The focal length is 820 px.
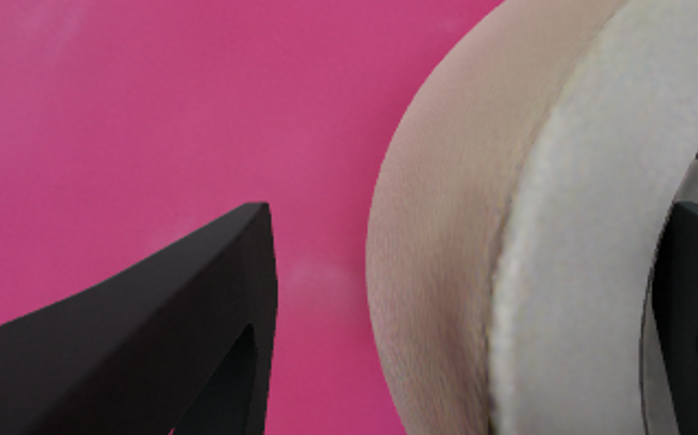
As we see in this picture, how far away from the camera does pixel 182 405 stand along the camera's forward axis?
0.06 meters

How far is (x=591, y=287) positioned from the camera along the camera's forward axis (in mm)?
88

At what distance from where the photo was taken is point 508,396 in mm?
88

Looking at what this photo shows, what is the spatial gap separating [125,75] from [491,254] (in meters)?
0.15

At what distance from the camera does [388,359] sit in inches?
5.65

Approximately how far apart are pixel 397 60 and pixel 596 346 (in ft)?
0.46

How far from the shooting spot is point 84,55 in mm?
214

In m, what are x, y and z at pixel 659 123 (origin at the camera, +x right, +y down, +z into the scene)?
(0.034, -0.010, 0.087)

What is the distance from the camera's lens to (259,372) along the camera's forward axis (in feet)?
0.29

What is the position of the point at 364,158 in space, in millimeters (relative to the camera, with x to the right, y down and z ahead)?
(4, -16, 217)

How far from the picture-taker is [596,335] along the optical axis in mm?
88

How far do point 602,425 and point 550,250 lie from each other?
0.065 ft

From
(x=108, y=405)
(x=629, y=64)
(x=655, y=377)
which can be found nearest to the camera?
(x=108, y=405)

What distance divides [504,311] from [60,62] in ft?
0.54

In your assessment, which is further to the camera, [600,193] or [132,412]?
[600,193]

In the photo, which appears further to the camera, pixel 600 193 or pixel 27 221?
pixel 27 221

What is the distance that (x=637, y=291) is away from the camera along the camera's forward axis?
8.8 cm

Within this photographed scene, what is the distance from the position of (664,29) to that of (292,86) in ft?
0.46

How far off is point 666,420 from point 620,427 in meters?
0.02

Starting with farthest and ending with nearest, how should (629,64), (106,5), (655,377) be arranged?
(106,5)
(655,377)
(629,64)

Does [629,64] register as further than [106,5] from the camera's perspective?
No

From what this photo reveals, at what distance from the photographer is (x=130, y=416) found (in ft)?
0.17

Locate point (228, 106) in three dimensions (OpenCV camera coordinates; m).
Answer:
(-0.031, -0.029, 0.215)
